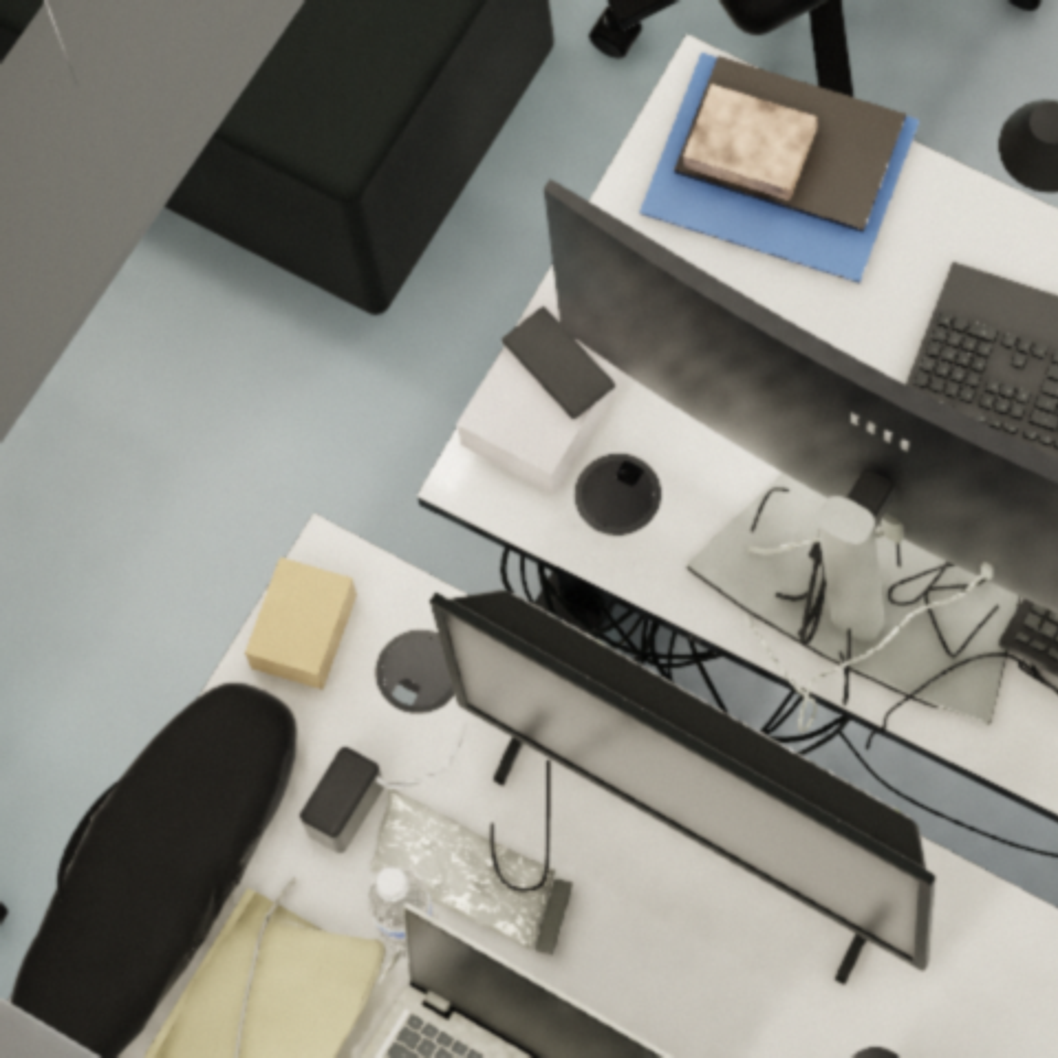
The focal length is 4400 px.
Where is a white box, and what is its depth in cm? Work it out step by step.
Position in the image: (547, 439)
Opposite edges: (487, 373), (590, 436)
Span in pixels = √((590 − 487)² + (436 − 373)²) = 121 px
Real span ≈ 12.7 cm
Distance from the camera = focal length × real span / span in pixels = 4400 × 12.7 / 121 = 461.8 cm
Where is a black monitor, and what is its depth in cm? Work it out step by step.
Position in the image: (860, 860)
Opposite edges: (441, 647), (932, 933)
Span in pixels = √((932 − 441)² + (933 − 647)²) = 568 px
Real span ≈ 56.0 cm
Distance from the camera = focal length × real span / span in pixels = 4400 × 56.0 / 568 = 433.8 cm
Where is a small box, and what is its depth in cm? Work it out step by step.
Position in the image: (779, 135)
Opposite edges: (696, 125), (804, 159)
Span in pixels = √((804 − 696)² + (159 − 125)²) = 113 px
Real span ≈ 12.2 cm
Distance from the camera = focal length × real span / span in pixels = 4400 × 12.2 / 113 = 475.0 cm
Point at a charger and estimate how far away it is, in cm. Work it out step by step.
Position in the image: (358, 792)
Opposite edges: (317, 841), (368, 758)
Span in pixels = √((368 − 317)² + (841 − 758)²) = 97 px
Real span ≈ 10.3 cm
Distance from the camera = focal length × real span / span in pixels = 4400 × 10.3 / 97 = 467.2 cm
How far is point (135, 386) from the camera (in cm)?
552.7
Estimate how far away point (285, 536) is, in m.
5.454
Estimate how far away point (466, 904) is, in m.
4.476
